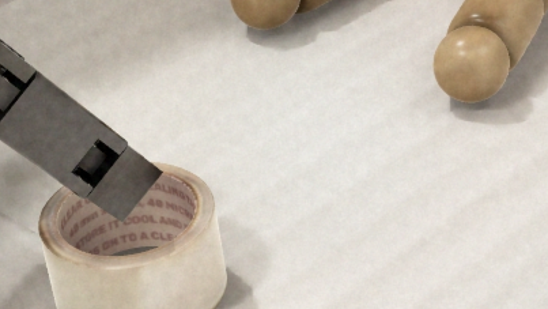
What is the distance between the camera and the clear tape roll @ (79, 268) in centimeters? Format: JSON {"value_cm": 93.4}
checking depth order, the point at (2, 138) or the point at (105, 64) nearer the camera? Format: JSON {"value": "point at (2, 138)"}
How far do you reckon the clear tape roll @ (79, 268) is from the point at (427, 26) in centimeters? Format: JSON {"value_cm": 36.1}
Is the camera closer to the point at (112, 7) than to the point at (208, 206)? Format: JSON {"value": false}
